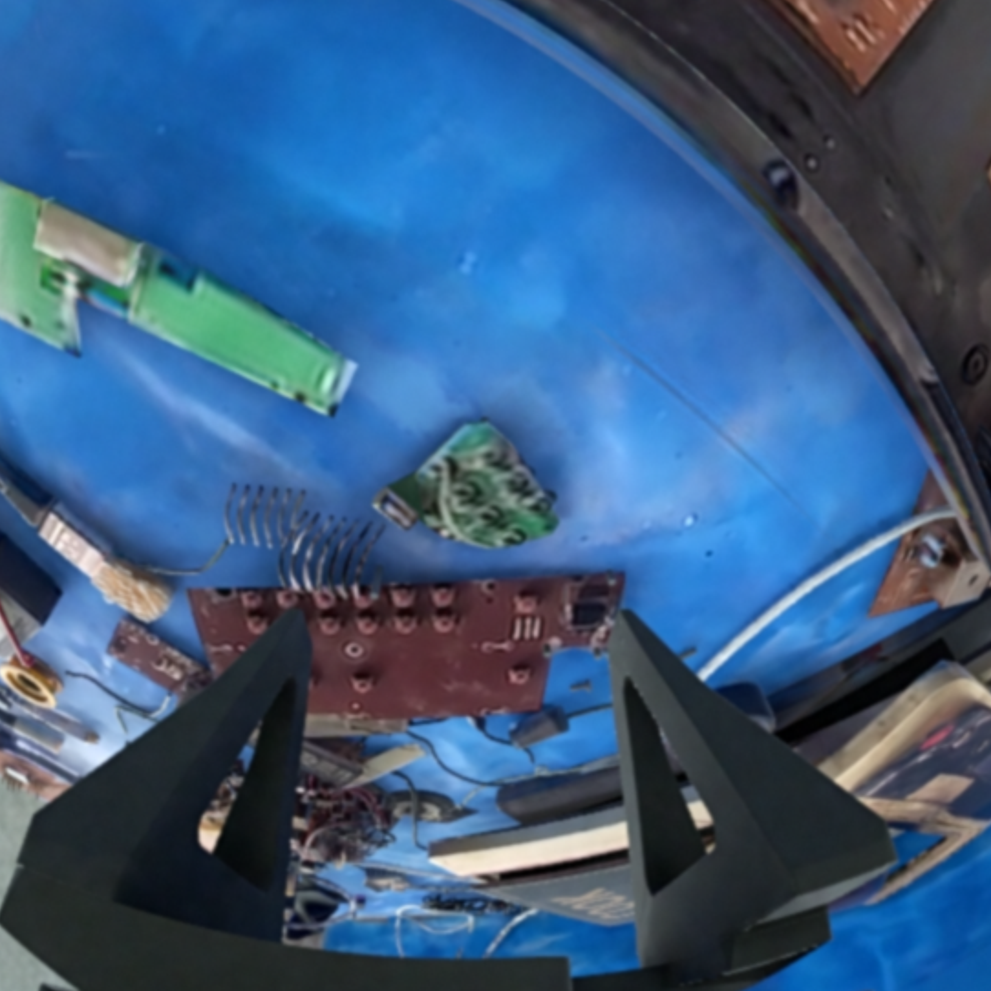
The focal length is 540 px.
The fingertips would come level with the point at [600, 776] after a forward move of 5cm.
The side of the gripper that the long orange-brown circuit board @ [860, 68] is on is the right.
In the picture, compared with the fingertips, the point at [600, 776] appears lower.
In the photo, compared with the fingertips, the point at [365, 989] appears lower.
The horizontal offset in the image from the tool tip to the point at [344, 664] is 4cm to the left.
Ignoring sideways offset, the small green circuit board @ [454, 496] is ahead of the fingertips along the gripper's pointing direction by 5cm.
